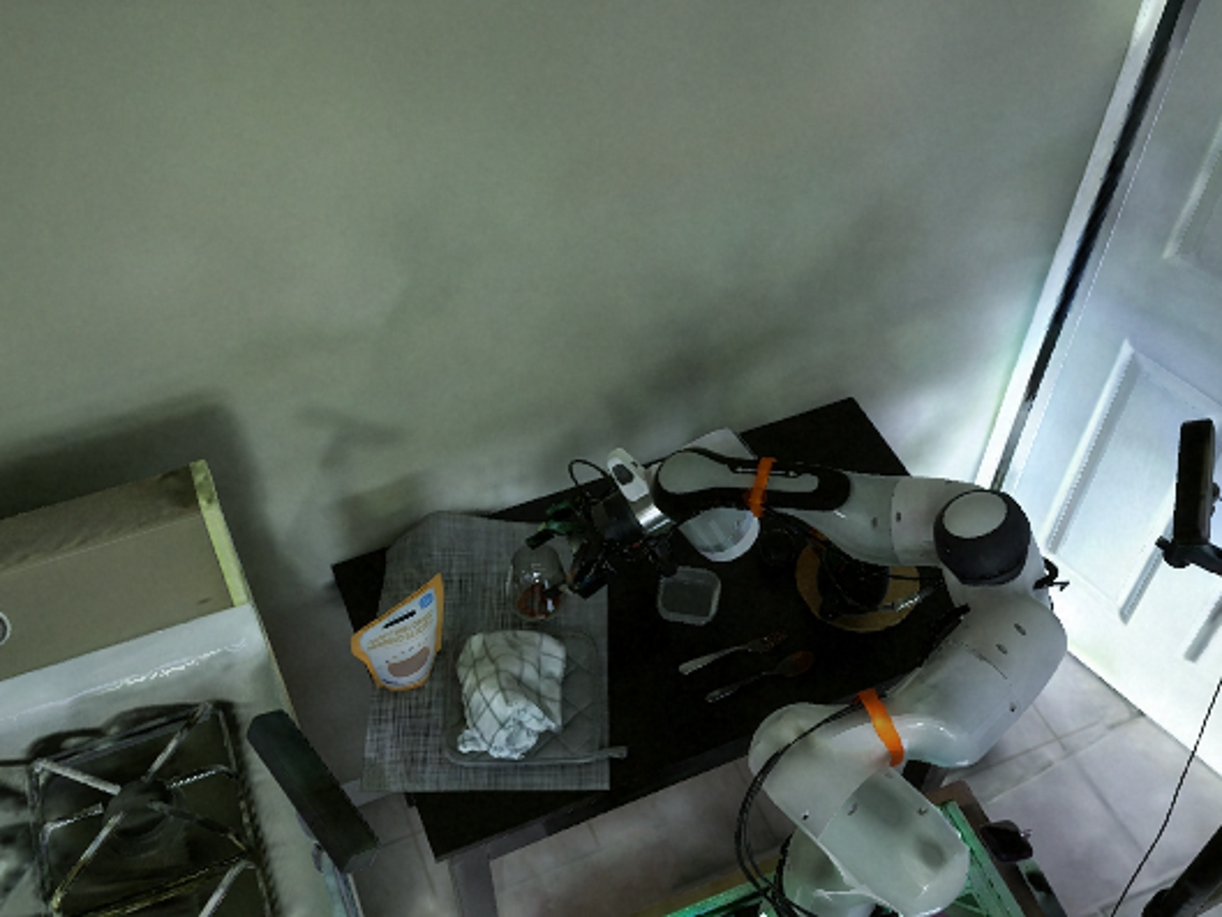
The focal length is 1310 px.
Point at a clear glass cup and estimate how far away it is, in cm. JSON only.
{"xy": [525, 592], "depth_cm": 184.1}
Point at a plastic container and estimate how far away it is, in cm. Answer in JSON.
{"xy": [687, 597], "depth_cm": 194.3}
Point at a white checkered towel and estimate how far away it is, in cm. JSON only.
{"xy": [513, 721], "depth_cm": 170.9}
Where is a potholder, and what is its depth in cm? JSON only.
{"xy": [576, 707], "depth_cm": 181.0}
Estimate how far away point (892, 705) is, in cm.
134.8
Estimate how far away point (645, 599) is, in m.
1.941
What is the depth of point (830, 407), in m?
2.197
